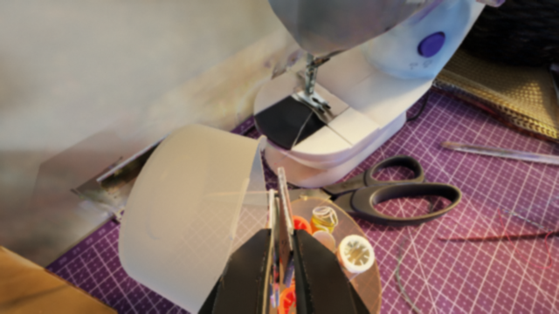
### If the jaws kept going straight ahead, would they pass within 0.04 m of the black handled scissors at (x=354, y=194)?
no

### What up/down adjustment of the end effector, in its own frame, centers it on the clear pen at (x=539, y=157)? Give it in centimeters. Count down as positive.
4.5

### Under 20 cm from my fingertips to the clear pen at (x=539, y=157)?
no

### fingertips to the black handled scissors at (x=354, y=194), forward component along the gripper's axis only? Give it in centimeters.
11.2

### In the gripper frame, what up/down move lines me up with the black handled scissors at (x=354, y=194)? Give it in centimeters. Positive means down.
6.1

